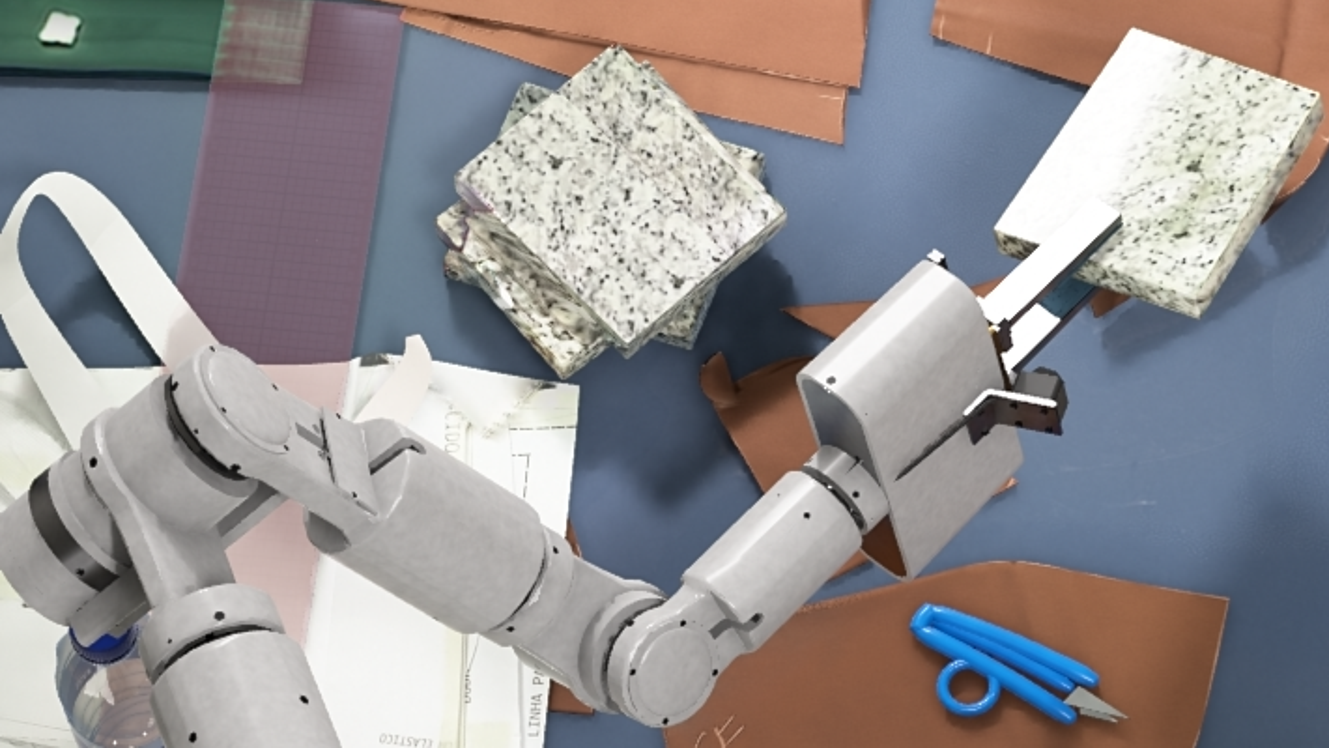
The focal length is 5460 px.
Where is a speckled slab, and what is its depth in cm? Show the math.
Pixel: (610, 201)
Edges: (532, 112), (710, 289)
Size in pixels = sqrt((710 - 532)^2 + (289 - 112)^2) = 251 px
Physical size: about 13.9 cm
Distance = focal length * physical size / size in pixels = 5460 * 13.9 / 251 = 302.4 cm
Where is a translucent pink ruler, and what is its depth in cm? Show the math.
Pixel: (296, 199)
Edges: (192, 181), (373, 211)
Size in pixels = sqrt((373 - 192)^2 + (211 - 181)^2) = 183 px
Physical size: about 10.1 cm
Distance = focal length * physical size / size in pixels = 5460 * 10.1 / 183 = 301.3 cm
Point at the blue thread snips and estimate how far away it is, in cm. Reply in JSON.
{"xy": [1028, 659], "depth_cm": 284.4}
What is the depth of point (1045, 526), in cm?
288.7
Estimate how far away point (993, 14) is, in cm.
302.3
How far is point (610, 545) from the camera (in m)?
2.88
